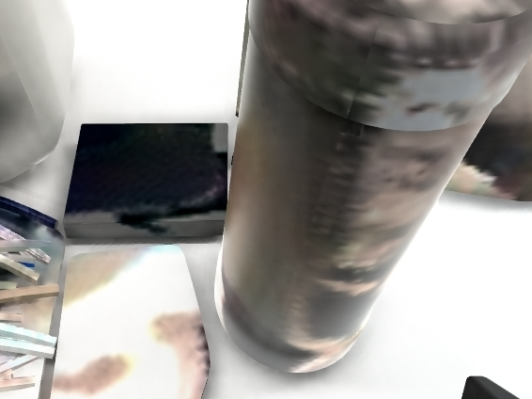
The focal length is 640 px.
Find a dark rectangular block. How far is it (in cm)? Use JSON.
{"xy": [126, 180], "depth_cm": 30.5}
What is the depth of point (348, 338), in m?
0.25
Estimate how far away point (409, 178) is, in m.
0.16
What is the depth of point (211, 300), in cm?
28.6
